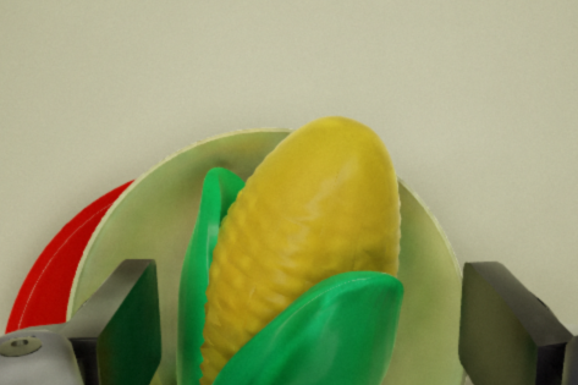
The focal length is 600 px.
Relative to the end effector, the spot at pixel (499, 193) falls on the right.
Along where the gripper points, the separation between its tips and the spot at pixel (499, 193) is 5.5 centimetres.
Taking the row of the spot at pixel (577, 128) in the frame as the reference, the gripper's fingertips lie below it.
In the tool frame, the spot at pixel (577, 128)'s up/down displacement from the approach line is 2.9 centimetres up.
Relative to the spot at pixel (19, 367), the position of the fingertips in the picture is higher.
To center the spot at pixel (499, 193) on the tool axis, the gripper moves 5.7 centimetres to the right and 1.1 centimetres up.
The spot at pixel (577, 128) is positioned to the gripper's right.
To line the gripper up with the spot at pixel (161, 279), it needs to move 3.6 centimetres to the left.
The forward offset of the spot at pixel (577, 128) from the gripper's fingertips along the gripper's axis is 6.9 centimetres.
